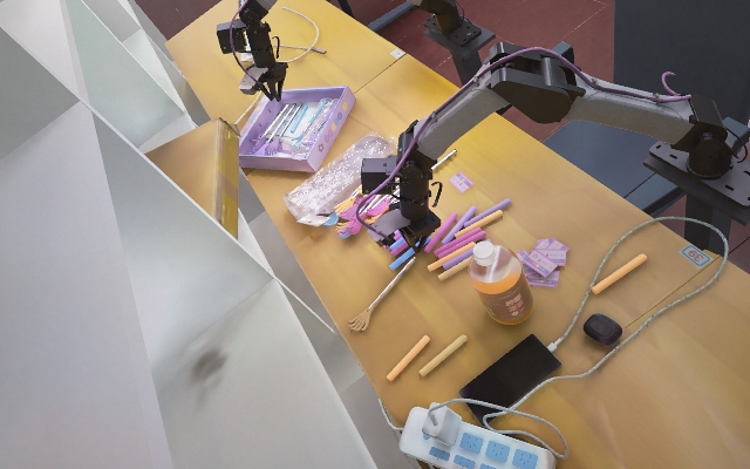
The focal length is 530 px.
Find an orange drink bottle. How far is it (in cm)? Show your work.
Location: (510, 281)
Opposite edges: (479, 297), (524, 274)
Size in pixels = sqrt((524 - 479)^2 + (297 - 274)^2) = 51 px
Real size: about 8.4 cm
Depth = focal length * real size / size in pixels = 530 * 8.4 / 51 = 87.3 cm
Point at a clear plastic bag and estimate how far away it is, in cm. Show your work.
Location: (318, 192)
Opposite edges: (297, 206), (382, 142)
Size in pixels = sqrt((382 - 297)^2 + (206 - 142)^2) = 106 px
Real size: about 27.0 cm
Depth = focal length * real size / size in pixels = 530 * 27.0 / 106 = 135.0 cm
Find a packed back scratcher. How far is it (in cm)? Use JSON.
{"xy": [304, 133], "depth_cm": 148.1}
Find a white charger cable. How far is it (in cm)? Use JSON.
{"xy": [552, 345], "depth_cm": 89.2}
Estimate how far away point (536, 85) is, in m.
0.760
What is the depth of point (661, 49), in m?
1.316
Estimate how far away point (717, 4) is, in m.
1.113
